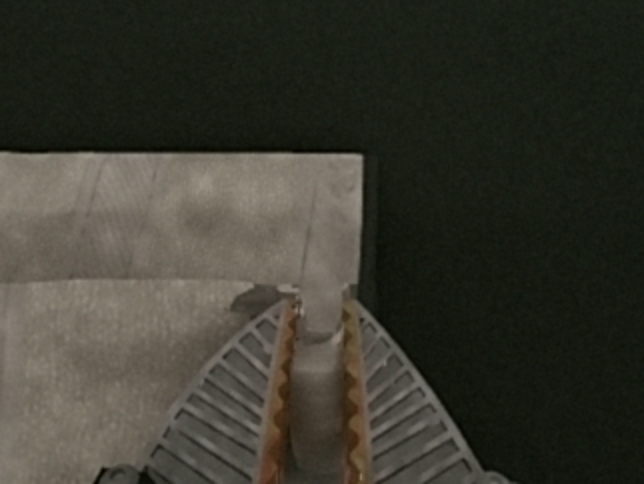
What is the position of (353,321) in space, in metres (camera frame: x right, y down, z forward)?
(0.005, 0.013, 0.098)

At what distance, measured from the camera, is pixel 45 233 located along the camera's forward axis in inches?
6.57

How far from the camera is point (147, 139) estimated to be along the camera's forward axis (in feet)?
0.596

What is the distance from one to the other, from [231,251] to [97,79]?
0.284ft

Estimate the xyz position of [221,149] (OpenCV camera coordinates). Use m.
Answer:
(-0.035, -0.033, 0.178)

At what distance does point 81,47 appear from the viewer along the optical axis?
0.191 m

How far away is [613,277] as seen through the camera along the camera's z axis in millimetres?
159

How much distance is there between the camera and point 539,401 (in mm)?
155

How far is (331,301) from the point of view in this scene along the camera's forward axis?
15.8 cm

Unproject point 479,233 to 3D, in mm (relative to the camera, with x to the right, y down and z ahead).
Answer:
(46, -5, 165)

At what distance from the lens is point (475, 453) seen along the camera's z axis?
6.10 inches

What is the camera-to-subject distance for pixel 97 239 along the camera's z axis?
0.542 feet

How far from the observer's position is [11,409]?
103mm
